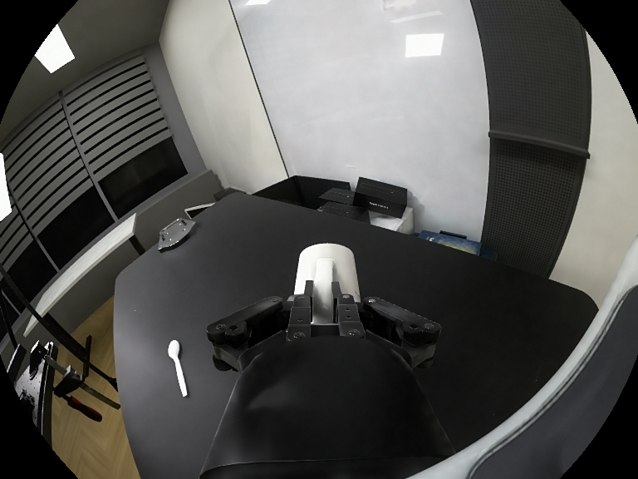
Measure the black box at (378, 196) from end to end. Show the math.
Real size ~ 19.7 cm
Edge pixels: (355, 191), (406, 204)
Size in the image = sqrt((406 - 355)**2 + (204 - 191)**2) = 53 px
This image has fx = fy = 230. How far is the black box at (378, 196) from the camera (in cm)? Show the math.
Depth = focal length * real size / size in the image = 230 * 19.7 / 53 = 85.5 cm
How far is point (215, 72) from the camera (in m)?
1.371
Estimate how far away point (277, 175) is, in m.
1.604
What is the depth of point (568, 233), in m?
0.429
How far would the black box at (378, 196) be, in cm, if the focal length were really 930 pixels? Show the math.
Depth = focal length * real size / size in the image = 930 * 19.7 / 53 = 345.7 cm
